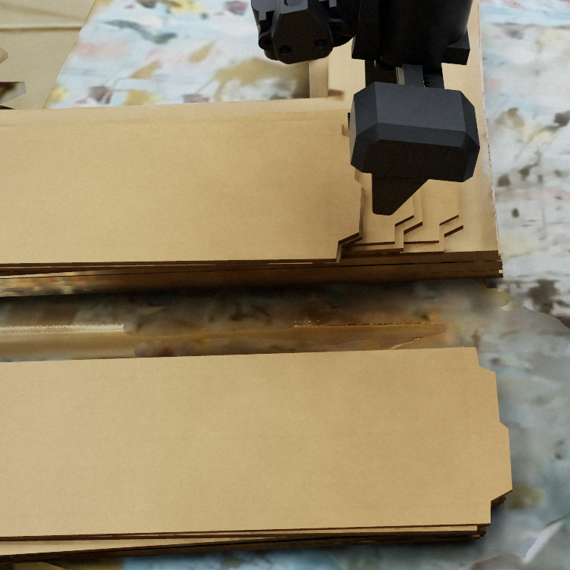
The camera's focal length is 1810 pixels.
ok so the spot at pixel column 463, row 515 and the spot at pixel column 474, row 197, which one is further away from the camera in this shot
the spot at pixel column 474, row 197

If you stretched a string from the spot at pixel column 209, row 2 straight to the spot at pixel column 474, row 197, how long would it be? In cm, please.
~30.5 centimetres

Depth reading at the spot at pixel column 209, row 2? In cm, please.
~124.3 centimetres

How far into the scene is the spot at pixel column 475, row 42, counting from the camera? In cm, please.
~113.4 centimetres

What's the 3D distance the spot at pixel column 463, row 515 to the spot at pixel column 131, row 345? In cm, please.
~22.8 centimetres

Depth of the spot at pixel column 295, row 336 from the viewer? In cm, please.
~100.1 centimetres

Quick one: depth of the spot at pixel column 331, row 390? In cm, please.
~94.2 centimetres

